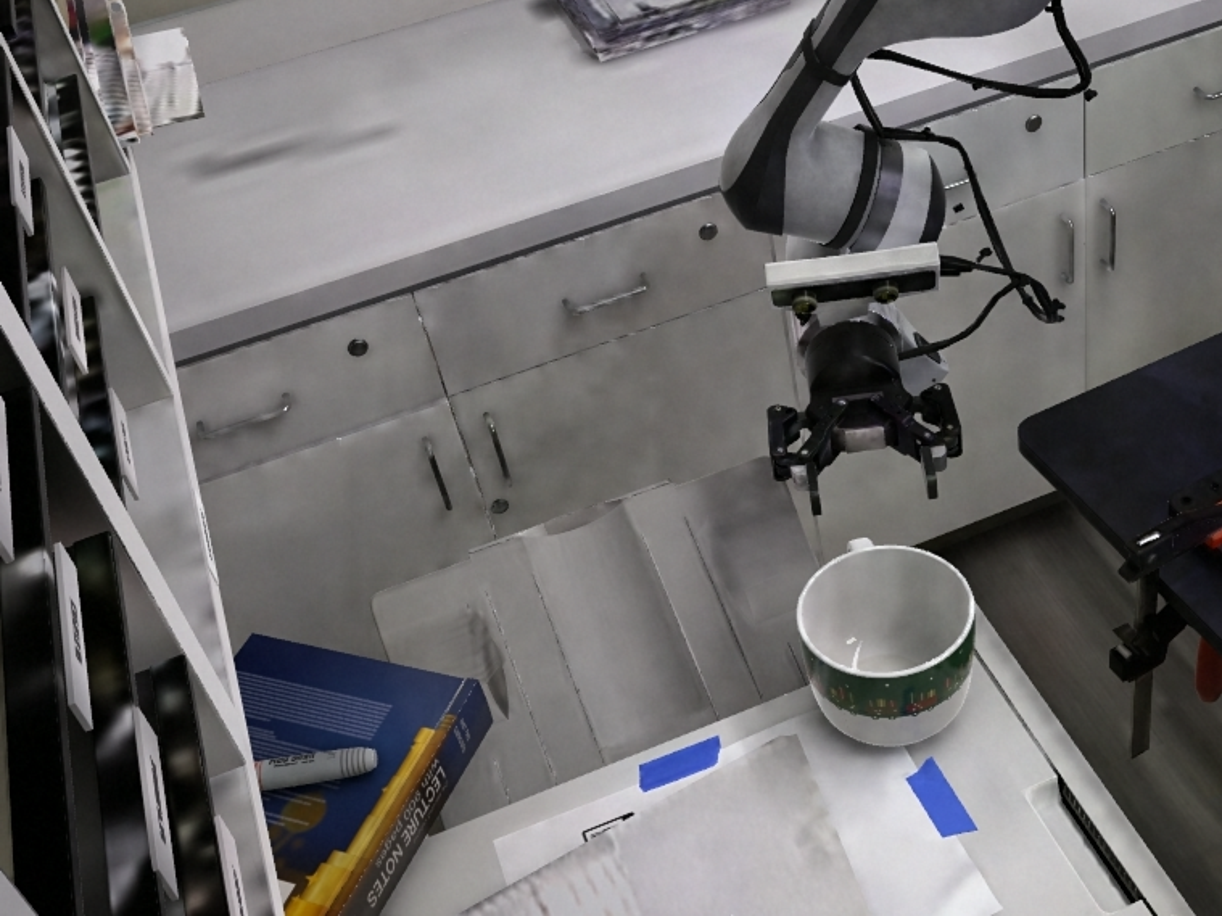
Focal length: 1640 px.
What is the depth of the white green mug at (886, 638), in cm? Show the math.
Real span ≈ 13.8 cm
Opposite edges: (886, 545), (886, 744)
Span in pixels = 744 − 545 = 199 px
Distance from the camera = focal length × real span / span in pixels = 1640 × 13.8 / 199 = 113.7 cm
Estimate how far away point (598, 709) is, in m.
1.25
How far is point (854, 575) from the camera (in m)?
1.15
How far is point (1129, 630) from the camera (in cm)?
116.5
